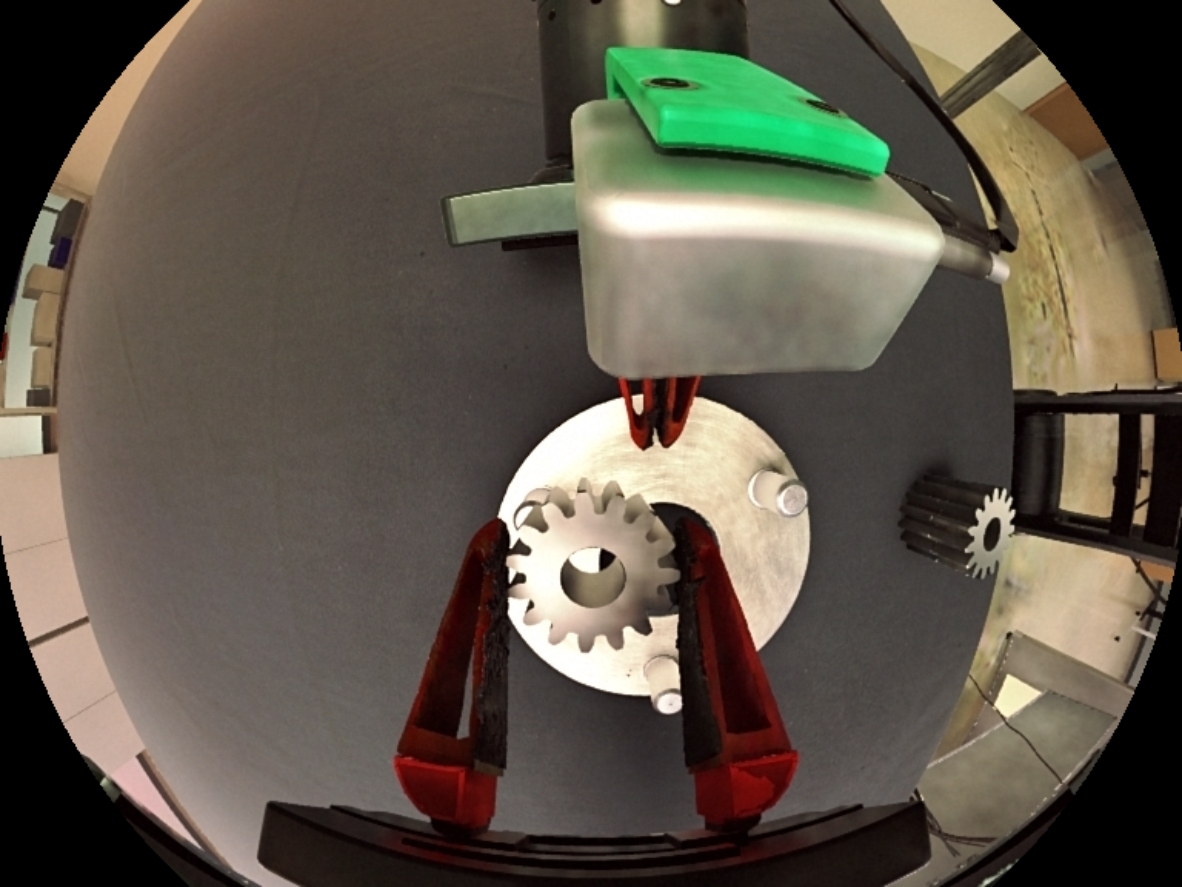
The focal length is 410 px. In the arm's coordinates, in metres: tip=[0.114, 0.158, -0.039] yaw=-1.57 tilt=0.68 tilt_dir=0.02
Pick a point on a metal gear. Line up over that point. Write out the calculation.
Metal gear: pixel (918, 519)
Going straight down, the gripper lands at: (593, 498)
Error right in the image ≈ 0.162 m
Error up in the image ≈ -0.015 m
Image right, in the arm's axes = (cos(yaw), sin(yaw)) = (cos(-1.57), sin(-1.57)) = (0.001, -1.000)
Image up, in the arm's axes = (-sin(yaw), cos(yaw)) = (1.000, 0.001)
Move = error right × image right + error up × image up = 0.162 × (0.001, -1.000) + (-0.015) × (1.000, 0.001) = (-0.015, -0.162) m
Goal = tip + move = (0.114, 0.158) + (-0.015, -0.162) = (0.099, -0.004) m
Distance to move = √((-0.015)² + (-0.162)²) = 0.163 m
Lined up to begin with (within 0.02 m)? 0.163 ≥ 0.02, so no
